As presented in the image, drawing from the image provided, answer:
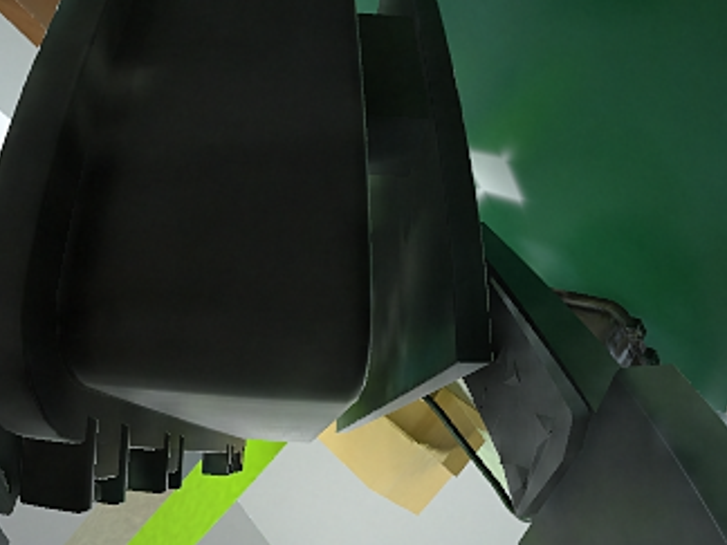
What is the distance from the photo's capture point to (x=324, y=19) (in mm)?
50

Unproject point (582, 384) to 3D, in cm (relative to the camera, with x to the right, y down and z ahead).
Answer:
(2.0, 1.0, 4.2)

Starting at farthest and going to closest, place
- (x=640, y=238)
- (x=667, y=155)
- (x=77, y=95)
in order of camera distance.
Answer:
1. (x=640, y=238)
2. (x=667, y=155)
3. (x=77, y=95)

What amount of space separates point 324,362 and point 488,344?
0.019 meters

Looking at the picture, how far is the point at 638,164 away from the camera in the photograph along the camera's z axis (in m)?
0.189

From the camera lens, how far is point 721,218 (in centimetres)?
17.2

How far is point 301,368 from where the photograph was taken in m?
0.039

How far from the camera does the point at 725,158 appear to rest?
149mm

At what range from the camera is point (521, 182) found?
266mm

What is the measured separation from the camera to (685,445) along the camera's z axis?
0.029 m

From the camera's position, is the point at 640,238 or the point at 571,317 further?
the point at 640,238

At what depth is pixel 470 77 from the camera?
0.223 m

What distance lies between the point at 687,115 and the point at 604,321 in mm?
163

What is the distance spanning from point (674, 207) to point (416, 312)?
7.16 inches

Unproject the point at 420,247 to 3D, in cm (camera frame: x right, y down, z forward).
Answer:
(0.8, -0.3, 6.6)

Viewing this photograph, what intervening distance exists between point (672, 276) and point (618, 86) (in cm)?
11.1

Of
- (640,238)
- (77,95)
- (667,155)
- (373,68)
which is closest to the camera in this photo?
(77,95)

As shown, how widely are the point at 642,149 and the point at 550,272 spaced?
151 mm

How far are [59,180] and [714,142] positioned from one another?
0.638 ft

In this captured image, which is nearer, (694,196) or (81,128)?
(81,128)

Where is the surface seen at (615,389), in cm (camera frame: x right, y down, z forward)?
(2.1, 0.9, 3.6)

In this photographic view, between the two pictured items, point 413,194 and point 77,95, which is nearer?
point 77,95

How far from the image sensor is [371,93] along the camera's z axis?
0.062 meters
